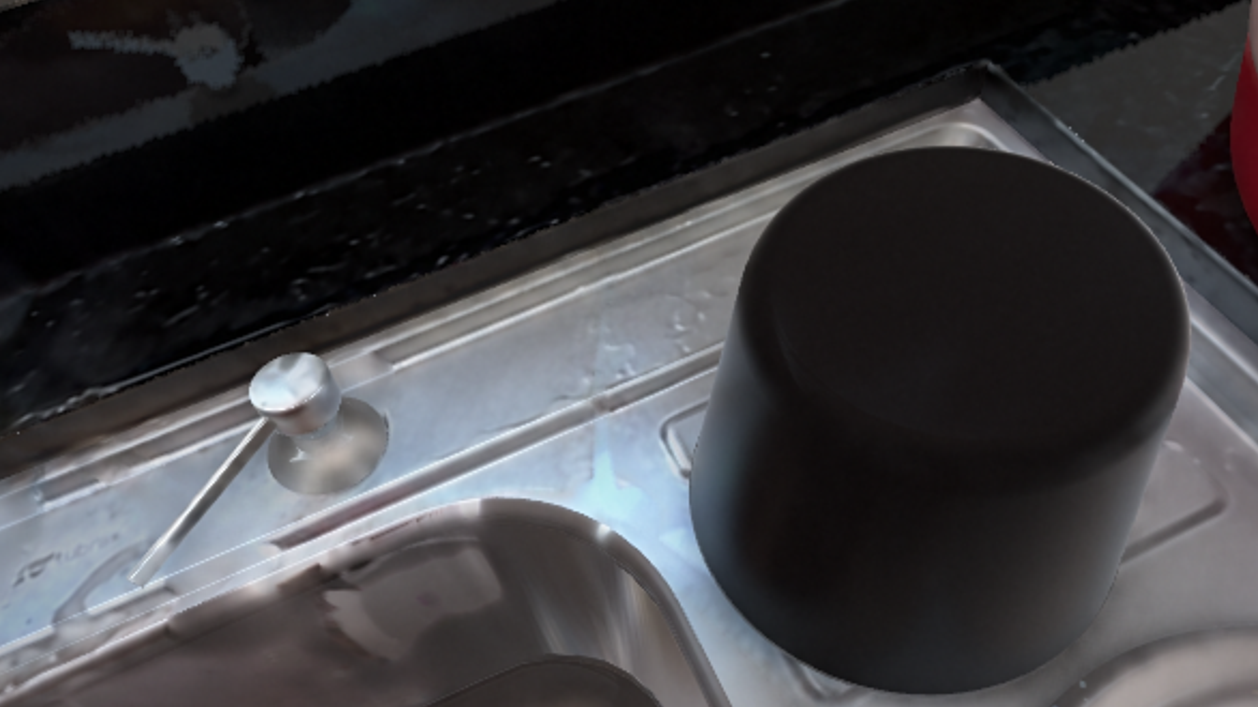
| the black cylinder width (millimeters) | 107 |
| the black cylinder span (millimeters) | 154 |
| the black cylinder at (x=937, y=549) ↔ the silver sink fixture at (x=308, y=390) distance (millimeters) | 205 |
